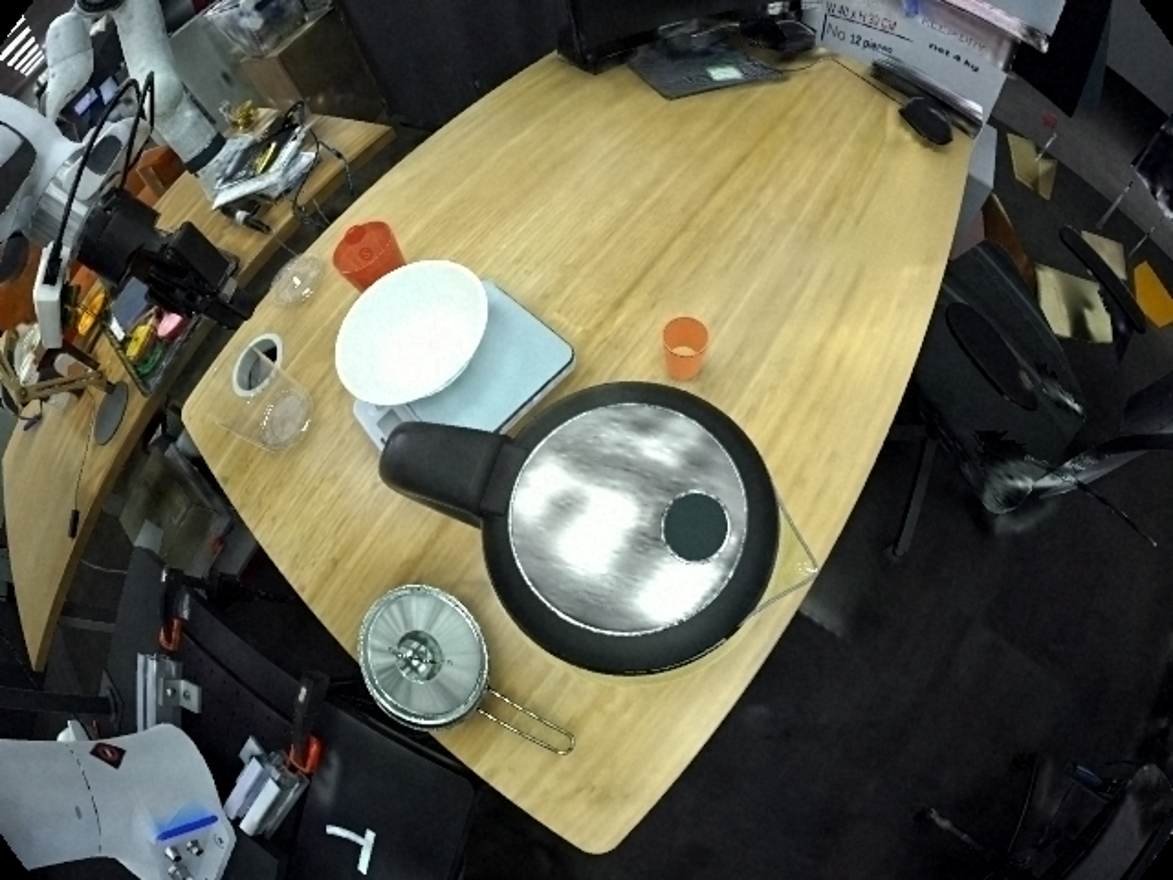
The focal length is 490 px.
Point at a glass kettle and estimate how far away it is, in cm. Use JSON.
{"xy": [614, 550], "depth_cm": 16.8}
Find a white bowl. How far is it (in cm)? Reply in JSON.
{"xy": [394, 336], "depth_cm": 46.7}
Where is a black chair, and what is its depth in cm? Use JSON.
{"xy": [994, 402], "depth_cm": 65.9}
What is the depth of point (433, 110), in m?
1.76
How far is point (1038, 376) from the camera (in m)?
0.66
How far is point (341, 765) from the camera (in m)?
0.35
